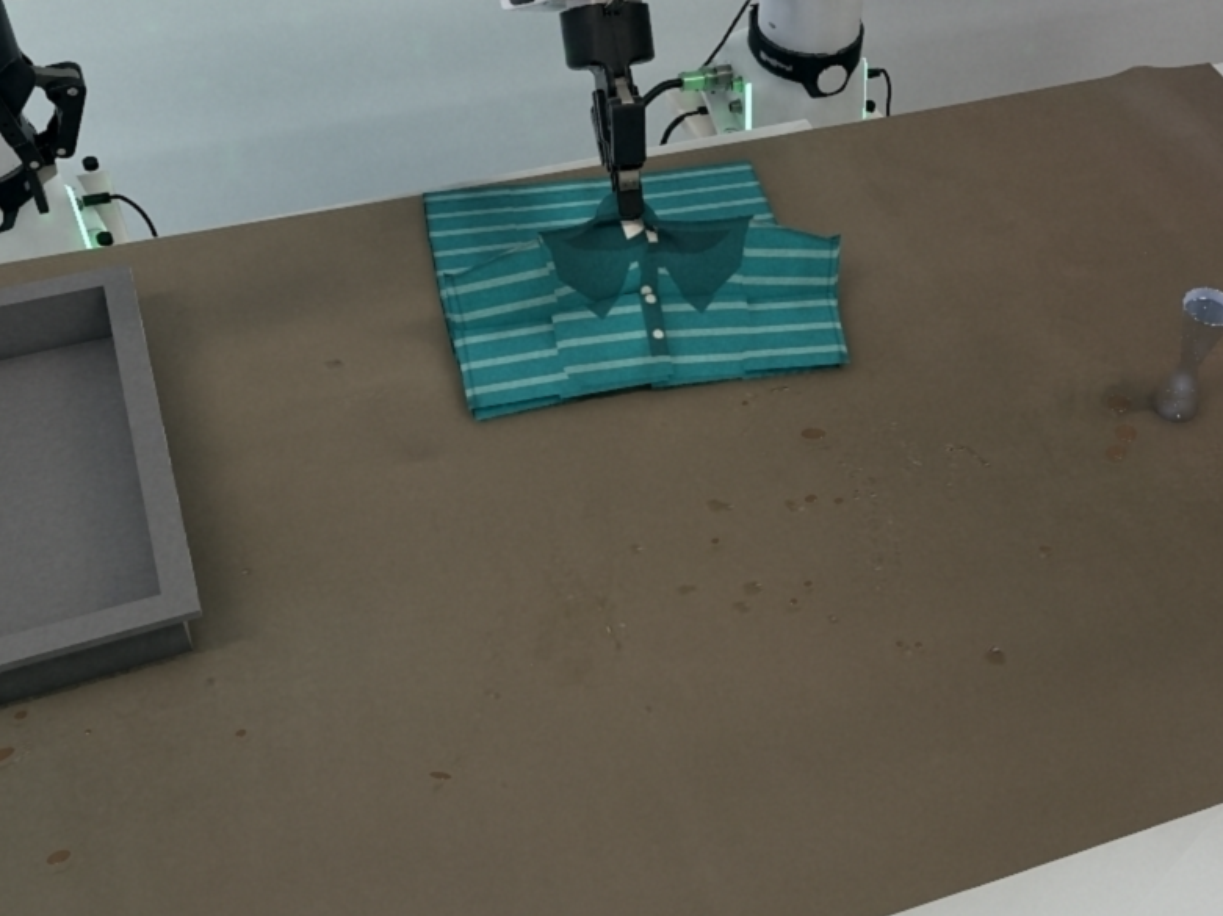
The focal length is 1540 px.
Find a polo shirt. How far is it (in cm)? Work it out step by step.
Location: (570, 309)
Edge pixels: (441, 307), (838, 249)
Apparent size = sqrt((838 - 441)^2 + (307 - 249)^2) = 401 px
Real size: about 34.6 cm
Distance = focal length * real size / apparent size = 1540 * 34.6 / 401 = 132.9 cm
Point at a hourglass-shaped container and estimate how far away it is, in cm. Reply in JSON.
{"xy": [1209, 324], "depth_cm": 123.1}
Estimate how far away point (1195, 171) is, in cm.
157.3
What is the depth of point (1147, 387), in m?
1.344
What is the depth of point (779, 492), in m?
1.226
